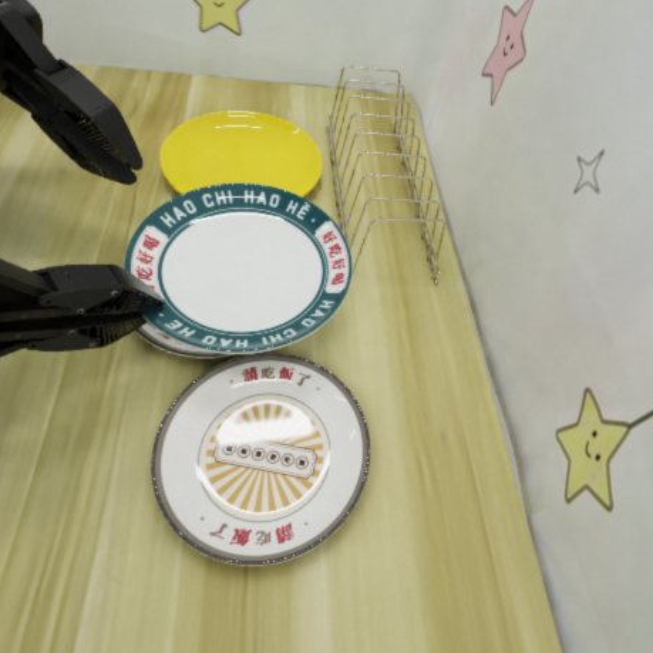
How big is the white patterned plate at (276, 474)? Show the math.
Physical size: about 17.7 cm
Opposite edges: (187, 386), (334, 532)
Apparent size = sqrt((334 - 187)^2 + (532 - 386)^2) = 207 px
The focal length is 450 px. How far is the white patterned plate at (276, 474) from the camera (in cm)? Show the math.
Depth = focal length * physical size / apparent size = 450 * 17.7 / 207 = 38.5 cm
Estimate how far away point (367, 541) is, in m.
0.371
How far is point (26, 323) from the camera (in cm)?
30.5
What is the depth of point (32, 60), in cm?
36.4
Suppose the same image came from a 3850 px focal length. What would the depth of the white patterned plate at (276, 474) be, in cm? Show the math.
Depth = focal length * physical size / apparent size = 3850 * 17.7 / 207 = 329.2 cm
